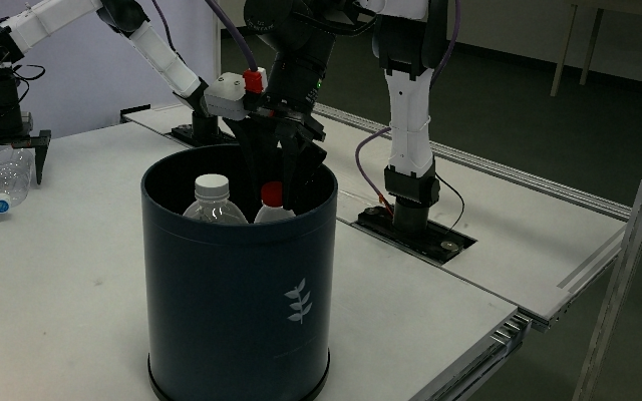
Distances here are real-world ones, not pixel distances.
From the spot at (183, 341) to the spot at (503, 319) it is 49.7 centimetres.
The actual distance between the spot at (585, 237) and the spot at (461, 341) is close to 44.9 centimetres.
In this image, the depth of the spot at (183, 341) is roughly 67.1 centimetres.
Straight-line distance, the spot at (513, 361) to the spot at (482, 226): 99.4 centimetres.
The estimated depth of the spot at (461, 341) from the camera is 87.6 centimetres.
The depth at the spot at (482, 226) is 119.5 centimetres.
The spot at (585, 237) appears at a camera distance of 117.9 centimetres.
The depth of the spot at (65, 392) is 74.2 centimetres.
